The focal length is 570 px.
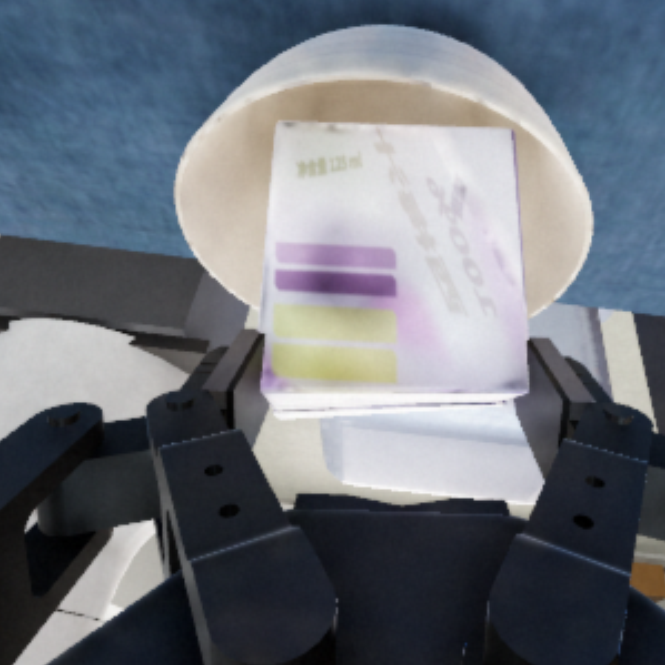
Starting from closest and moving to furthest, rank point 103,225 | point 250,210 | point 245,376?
1. point 245,376
2. point 250,210
3. point 103,225

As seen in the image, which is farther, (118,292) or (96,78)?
(118,292)

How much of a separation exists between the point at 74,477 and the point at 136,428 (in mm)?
13

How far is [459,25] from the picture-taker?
0.518ft

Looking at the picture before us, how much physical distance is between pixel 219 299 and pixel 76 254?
0.097 m

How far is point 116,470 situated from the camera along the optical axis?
0.106 metres

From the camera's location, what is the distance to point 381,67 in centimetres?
11.3

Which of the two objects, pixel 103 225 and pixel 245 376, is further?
pixel 103 225

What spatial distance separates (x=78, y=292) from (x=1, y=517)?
0.312 meters

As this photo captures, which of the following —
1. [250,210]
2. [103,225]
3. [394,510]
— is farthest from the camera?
[103,225]

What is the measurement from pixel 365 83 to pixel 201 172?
2.42 inches

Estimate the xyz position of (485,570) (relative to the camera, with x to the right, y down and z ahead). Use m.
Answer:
(0.019, 0.028, 0.073)

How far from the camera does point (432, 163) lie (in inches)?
5.94

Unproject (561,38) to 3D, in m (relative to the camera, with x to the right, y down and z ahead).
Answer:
(0.070, -0.090, 0.156)

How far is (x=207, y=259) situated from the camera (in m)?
0.184

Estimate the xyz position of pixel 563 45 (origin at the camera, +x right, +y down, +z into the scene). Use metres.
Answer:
(0.071, -0.088, 0.158)

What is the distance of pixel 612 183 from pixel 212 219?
148 millimetres

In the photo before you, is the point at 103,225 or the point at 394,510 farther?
the point at 103,225

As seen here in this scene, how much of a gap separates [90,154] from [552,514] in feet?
0.742

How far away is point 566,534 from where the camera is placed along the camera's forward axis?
0.229 feet

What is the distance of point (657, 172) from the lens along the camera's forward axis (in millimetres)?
194

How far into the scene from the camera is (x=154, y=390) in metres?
0.372

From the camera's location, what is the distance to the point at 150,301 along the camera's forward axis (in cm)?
36.7
